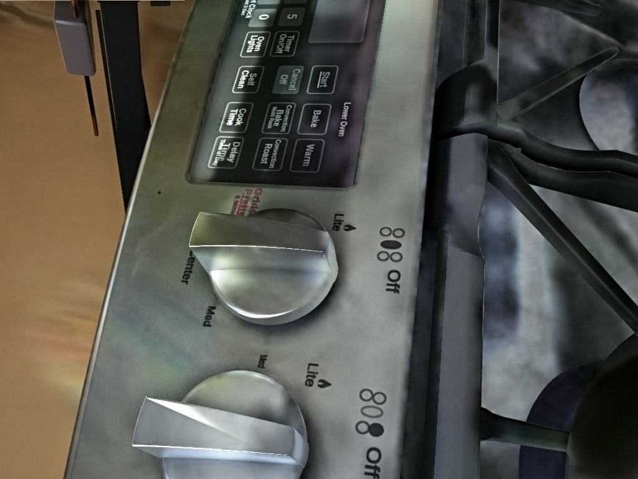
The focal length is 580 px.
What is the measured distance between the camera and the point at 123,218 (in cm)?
122.7

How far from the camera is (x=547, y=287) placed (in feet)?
1.08

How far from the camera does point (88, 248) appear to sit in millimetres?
1183

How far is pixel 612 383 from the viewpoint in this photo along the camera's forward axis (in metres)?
0.19

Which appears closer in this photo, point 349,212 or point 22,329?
point 349,212

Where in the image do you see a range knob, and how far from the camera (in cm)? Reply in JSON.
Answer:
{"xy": [255, 285], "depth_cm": 22.7}

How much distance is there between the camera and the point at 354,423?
8.28 inches

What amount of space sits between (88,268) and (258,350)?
1034mm

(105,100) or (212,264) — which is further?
(105,100)

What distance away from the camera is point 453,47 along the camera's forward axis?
0.34 m

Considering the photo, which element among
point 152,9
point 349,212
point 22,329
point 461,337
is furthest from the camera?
point 152,9

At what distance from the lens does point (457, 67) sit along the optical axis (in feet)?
1.08

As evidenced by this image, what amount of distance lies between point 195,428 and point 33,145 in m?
1.25

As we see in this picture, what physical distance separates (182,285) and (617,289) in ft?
0.61

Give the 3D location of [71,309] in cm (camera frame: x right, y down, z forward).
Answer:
(-48.1, 13.7, 112.2)

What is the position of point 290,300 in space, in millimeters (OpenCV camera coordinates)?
(-11, 24, 222)

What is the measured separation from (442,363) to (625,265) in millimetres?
191

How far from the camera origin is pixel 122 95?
1042 millimetres
